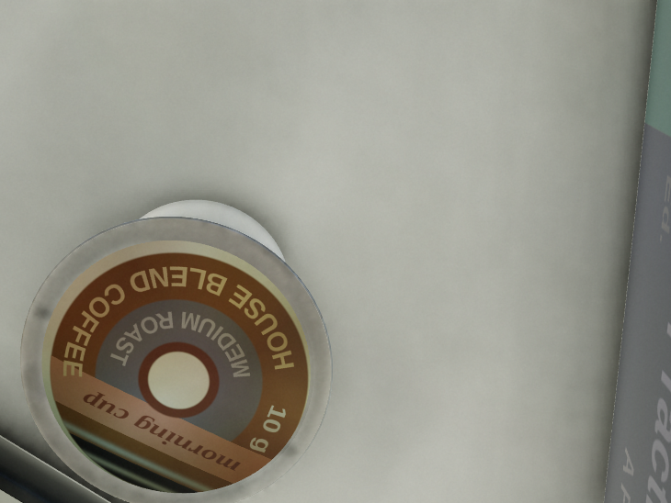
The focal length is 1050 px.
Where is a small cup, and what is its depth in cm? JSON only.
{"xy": [163, 316], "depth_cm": 15.7}
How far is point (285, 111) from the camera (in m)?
0.194
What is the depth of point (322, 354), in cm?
16.0
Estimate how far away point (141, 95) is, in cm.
19.3
